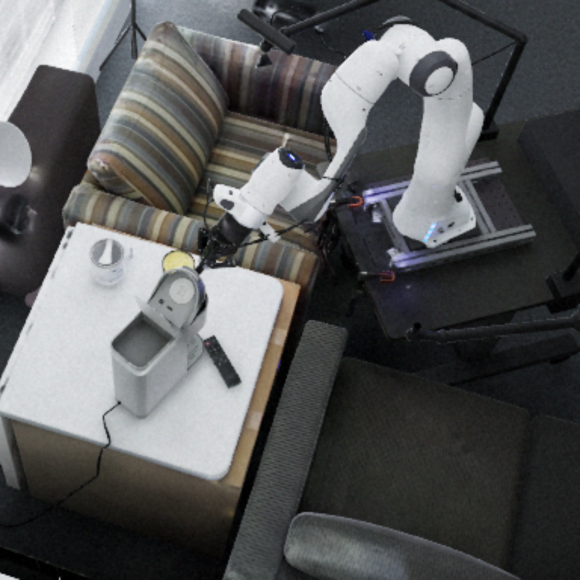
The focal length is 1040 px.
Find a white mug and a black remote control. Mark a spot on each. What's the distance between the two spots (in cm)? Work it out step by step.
White mug: at (112, 280), depth ≈ 278.5 cm
Black remote control: at (227, 367), depth ≈ 268.6 cm
Gap in the image plane ≈ 38.0 cm
Depth gap = 278.5 - 268.6 = 9.9 cm
Straight-line distance = sqrt(gap in the image plane^2 + depth gap^2) = sqrt(38.0^2 + 9.9^2) = 39.3 cm
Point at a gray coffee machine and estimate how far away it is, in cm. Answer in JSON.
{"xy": [135, 358], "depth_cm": 242.3}
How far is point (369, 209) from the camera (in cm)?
288.2
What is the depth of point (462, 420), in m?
2.908
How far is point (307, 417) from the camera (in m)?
2.698
